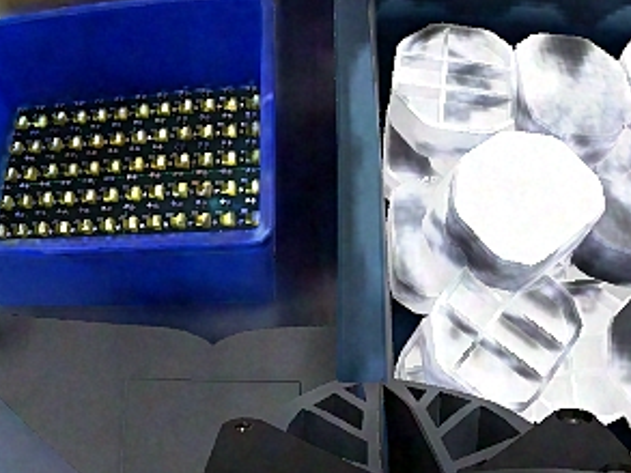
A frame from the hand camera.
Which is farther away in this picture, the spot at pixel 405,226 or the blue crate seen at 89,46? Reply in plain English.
Comparing the blue crate seen at 89,46 and the spot at pixel 405,226, the more distant object is the blue crate seen at 89,46.
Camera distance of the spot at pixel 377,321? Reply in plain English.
The z-distance from the camera to the spot at pixel 377,321 is 142 mm.
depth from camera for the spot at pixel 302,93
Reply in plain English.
The estimated depth of the spot at pixel 302,93 from the camera is 1172 mm.
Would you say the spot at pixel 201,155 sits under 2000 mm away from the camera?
yes
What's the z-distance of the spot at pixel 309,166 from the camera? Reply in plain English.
From the viewpoint of this photo, the spot at pixel 309,166 is 1110 mm away.
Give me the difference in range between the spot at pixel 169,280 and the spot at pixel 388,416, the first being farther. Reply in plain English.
Behind the spot at pixel 388,416, at a greater camera distance, sits the spot at pixel 169,280, by 774 mm.
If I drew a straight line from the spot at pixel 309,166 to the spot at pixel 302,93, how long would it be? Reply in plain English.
The distance from the spot at pixel 309,166 to the spot at pixel 302,93 is 158 mm.
